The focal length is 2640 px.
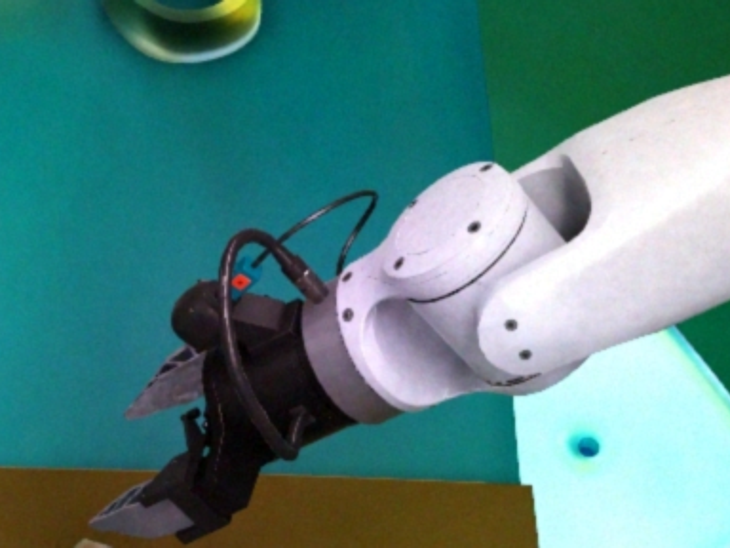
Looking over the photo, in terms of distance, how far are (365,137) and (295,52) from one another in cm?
9.5

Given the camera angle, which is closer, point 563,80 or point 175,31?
point 175,31

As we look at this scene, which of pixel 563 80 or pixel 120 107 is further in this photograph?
pixel 563 80

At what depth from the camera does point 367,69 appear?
6.203ft

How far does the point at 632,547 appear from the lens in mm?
2017

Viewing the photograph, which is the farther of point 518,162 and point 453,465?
point 518,162

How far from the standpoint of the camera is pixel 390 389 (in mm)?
1289

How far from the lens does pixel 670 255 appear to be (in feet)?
4.036

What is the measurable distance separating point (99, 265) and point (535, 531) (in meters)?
0.343

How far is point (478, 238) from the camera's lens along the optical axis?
123.3 centimetres

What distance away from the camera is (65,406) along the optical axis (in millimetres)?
1659

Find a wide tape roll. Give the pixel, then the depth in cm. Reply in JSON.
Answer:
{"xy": [177, 33], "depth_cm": 185.5}

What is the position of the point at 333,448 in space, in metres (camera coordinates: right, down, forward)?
(-0.020, 0.110, 1.661)

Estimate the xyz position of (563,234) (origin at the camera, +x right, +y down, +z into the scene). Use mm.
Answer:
(100, -20, 1323)

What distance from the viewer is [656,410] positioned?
2100 millimetres

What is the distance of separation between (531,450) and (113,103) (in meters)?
0.458

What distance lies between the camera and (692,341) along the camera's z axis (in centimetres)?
273.7

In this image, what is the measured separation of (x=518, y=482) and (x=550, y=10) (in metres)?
1.460
